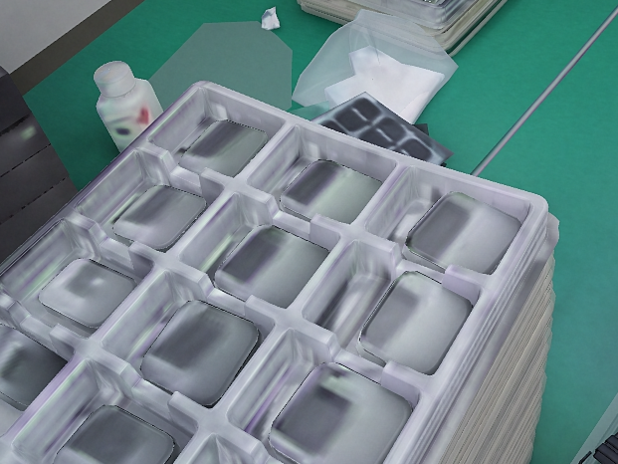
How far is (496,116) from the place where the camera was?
2.541 feet

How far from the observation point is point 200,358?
32.2 centimetres

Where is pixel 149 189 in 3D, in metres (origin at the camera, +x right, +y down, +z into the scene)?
(-0.090, -0.024, 0.402)

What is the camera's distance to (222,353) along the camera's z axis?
1.053 ft

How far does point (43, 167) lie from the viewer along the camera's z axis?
1.907 ft

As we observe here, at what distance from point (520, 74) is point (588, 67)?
0.238 feet

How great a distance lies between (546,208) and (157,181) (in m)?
0.22

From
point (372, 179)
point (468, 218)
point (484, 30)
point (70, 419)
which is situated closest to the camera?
point (70, 419)

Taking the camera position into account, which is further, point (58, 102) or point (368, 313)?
point (58, 102)

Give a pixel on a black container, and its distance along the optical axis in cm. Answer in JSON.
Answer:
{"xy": [30, 184], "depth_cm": 58.1}

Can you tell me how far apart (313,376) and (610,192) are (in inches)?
19.02

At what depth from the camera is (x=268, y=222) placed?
0.38 meters

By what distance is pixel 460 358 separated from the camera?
291 millimetres

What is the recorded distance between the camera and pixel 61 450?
0.995 feet

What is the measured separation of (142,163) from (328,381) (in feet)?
0.60

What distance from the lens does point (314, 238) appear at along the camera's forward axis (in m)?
0.36

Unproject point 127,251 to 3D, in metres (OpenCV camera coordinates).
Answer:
(-0.095, 0.010, 0.371)

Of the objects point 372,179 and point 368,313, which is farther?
point 372,179
